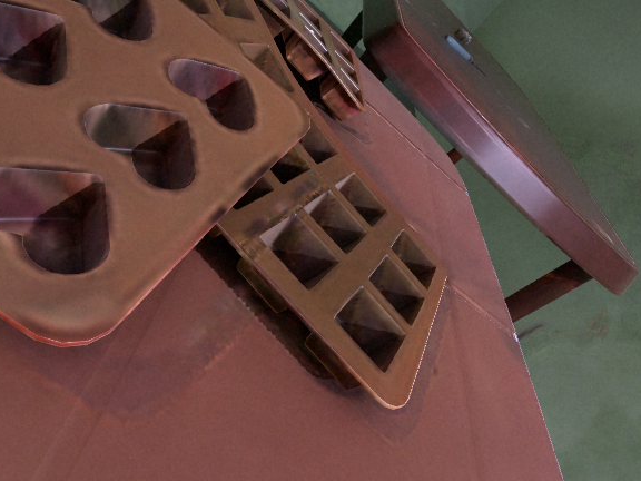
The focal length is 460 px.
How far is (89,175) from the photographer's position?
109 mm

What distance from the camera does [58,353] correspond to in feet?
0.35

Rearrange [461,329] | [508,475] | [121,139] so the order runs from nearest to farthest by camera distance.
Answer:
[121,139], [508,475], [461,329]

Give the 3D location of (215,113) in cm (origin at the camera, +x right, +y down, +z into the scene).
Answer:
(-3.7, -4.5, 16.4)

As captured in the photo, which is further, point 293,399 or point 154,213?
point 293,399

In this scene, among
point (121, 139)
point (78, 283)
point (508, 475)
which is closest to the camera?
point (78, 283)

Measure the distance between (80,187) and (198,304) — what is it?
48 millimetres

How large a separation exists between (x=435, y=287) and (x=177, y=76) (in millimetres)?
140

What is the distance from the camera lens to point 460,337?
0.24 metres

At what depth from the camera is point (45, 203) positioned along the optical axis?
112 mm

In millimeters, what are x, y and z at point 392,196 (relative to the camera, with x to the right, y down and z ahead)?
(46, -28, 292)

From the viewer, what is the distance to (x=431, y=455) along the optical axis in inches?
6.68

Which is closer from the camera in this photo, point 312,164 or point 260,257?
point 260,257

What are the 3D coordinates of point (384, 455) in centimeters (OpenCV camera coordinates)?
(2.2, 7.3, 15.4)

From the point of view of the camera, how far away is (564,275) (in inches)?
36.07

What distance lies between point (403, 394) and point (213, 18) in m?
0.16

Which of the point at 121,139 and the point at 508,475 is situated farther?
the point at 508,475

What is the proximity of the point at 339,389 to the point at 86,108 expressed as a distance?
0.376 ft

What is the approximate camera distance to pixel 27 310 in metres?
0.09

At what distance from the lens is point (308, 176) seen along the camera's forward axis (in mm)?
194

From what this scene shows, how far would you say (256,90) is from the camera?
0.16 meters

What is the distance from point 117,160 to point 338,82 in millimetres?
191

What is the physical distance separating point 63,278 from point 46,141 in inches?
1.35
